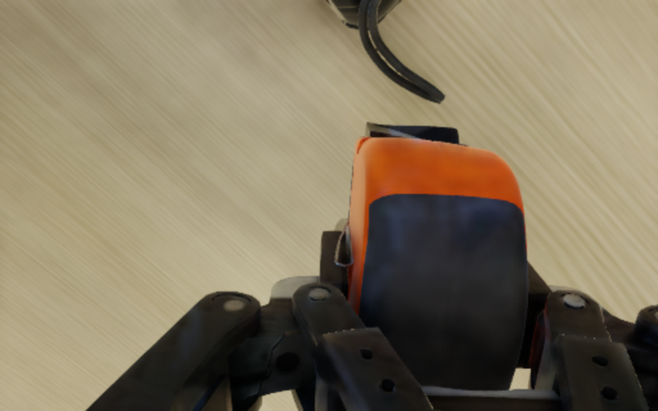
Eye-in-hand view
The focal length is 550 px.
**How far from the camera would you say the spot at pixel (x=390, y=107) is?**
27.8 centimetres.

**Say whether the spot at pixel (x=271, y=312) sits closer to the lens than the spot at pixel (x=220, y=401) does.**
No.

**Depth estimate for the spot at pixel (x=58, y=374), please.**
32.3 centimetres.

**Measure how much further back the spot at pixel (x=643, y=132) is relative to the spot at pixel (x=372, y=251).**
15.6 centimetres.

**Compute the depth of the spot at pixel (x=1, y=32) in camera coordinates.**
26.3 centimetres.

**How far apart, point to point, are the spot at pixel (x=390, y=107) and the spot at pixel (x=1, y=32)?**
19.0 centimetres.

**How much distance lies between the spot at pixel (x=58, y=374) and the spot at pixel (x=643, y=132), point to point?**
34.9 centimetres.

